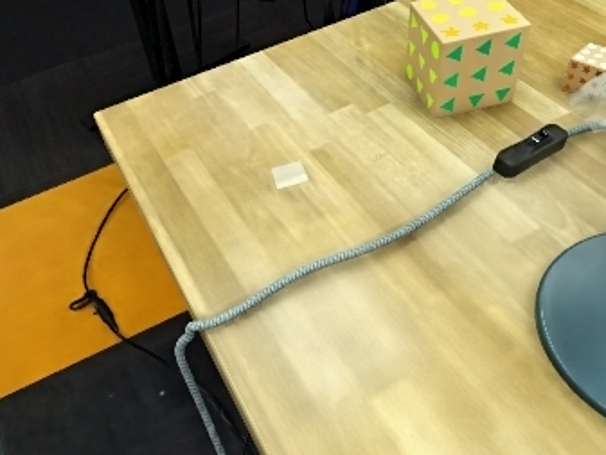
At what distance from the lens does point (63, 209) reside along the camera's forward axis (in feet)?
4.950

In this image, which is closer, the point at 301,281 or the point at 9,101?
the point at 301,281

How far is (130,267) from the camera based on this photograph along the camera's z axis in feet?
4.437

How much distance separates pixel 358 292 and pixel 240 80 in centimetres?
27.5

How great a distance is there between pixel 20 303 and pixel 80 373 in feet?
0.892

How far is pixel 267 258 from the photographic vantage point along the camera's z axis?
1.309ft

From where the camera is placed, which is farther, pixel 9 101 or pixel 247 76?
pixel 9 101

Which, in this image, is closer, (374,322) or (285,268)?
(374,322)

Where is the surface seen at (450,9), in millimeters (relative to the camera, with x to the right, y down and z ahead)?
(116, -172, 470)

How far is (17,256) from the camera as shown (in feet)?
4.605

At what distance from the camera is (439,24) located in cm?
45.6

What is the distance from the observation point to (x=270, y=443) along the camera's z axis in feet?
1.010

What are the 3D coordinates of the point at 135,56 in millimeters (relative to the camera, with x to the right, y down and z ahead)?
(-595, -603, 2021)

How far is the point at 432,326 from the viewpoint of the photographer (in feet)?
1.156

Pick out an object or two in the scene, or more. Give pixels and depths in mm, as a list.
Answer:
- desk lamp [594, 333]: 332 mm
- light wood cube [446, 31]: 448 mm

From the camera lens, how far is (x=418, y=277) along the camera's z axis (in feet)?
1.241

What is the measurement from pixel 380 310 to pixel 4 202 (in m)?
1.482

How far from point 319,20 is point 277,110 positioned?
1.688 metres
